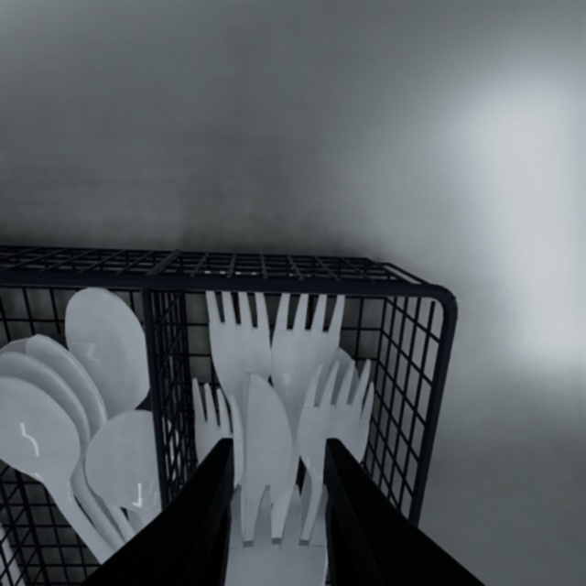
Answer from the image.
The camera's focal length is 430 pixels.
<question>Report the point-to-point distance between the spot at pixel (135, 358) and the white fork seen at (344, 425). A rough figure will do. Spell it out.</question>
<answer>nine centimetres</answer>
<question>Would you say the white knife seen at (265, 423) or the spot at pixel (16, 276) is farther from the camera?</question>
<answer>the white knife seen at (265, 423)</answer>
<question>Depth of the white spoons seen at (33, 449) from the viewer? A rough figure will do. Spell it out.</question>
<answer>seventeen centimetres</answer>
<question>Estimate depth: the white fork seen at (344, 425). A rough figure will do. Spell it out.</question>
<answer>eighteen centimetres</answer>
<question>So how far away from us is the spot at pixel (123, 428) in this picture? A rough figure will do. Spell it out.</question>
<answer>seventeen centimetres</answer>
